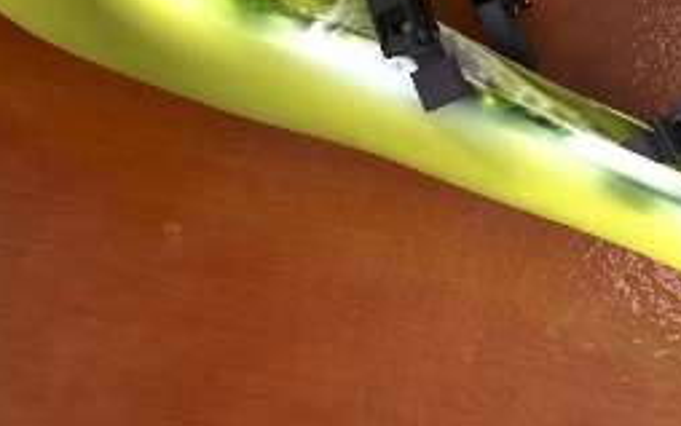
The spot at pixel 33,30 is how far from the camera in inches? Return JSON.
Answer:
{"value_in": 36.4}
At what distance from the camera does the spot at pixel 676,231 appear in inches? Return JSON.
Answer:
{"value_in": 32.0}
Let me know the depth of the spot at pixel 333,52. In inches, please. Return JSON.
Answer:
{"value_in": 33.6}
Could you tell me how far apart the spot at pixel 333,52 and the spot at pixel 33,30 really are in inches? Return JSON.
Answer:
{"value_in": 5.8}
How much distance separates the camera from the spot at pixel 556,218 in inches? Return JSON.
Answer:
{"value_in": 33.3}
Please tell me the depth of the spot at pixel 564,188 as seen from the camera. In inches, please. Return JSON.
Answer:
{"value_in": 32.7}
Estimate how far from the lens the spot at pixel 486,1 is. In inches, please. Return JSON.
Answer:
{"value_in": 35.6}
please estimate depth for the spot at pixel 347,54
In inches, please. Return JSON.
Answer:
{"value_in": 33.5}
